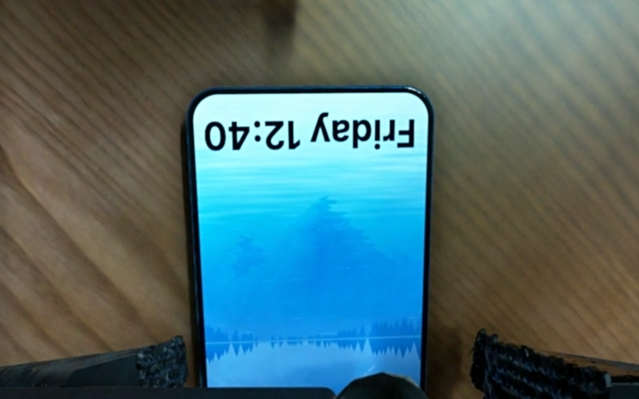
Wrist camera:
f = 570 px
Input: How far off is the spot at column 559, row 88 from whoever took this picture? Measure in centimeters. Reply in plain English.
Output: The picture puts the spot at column 559, row 88 at a depth of 18.1 cm.
Input: dist the spot at column 490, row 241 to the spot at column 559, row 88? Measure in centimeters. Reply in plain English.
Output: A straight line from the spot at column 490, row 241 to the spot at column 559, row 88 would be 5.4 cm long.
Input: Find the depth of the spot at column 418, row 243. Measure in centimeters. Reply in plain English.
Output: The distance between the lens and the spot at column 418, row 243 is 18.2 cm.
Input: distance from camera to the spot at column 76, row 243? Measure in centimeters. Reply in plain English.
Output: The depth of the spot at column 76, row 243 is 18.7 cm.
Input: What depth would a depth sensor at the camera report for the spot at column 560, row 47? Measure in centimeters. Reply in plain English.
Output: The depth at the spot at column 560, row 47 is 17.8 cm.
Input: Check the photo: how much farther is the spot at column 25, row 277 than the spot at column 20, row 366? Measure in centimeters. Reply in plain English.
Output: Subtracting the depth of the spot at column 20, row 366 from that of the spot at column 25, row 277 gives 7.4 cm.
Input: How far away does the spot at column 490, row 241 sit from the point where this was shot? Measure in centimeters. Reply in plain English.
Output: The spot at column 490, row 241 lies at roughly 19.1 cm from the camera.
Input: From the spot at column 25, row 277, how far is the spot at column 20, row 366? Measure in centimeters. Reply in plain English.
Output: The vector from the spot at column 25, row 277 to the spot at column 20, row 366 has a length of 8.3 cm.
